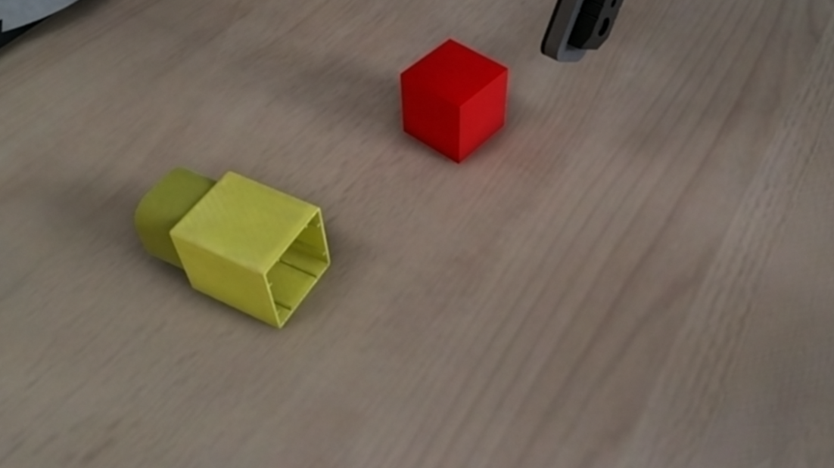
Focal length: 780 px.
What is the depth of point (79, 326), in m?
0.259
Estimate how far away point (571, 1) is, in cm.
24.5
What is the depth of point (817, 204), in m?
0.297
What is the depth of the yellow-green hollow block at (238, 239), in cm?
25.6
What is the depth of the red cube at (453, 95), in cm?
30.9
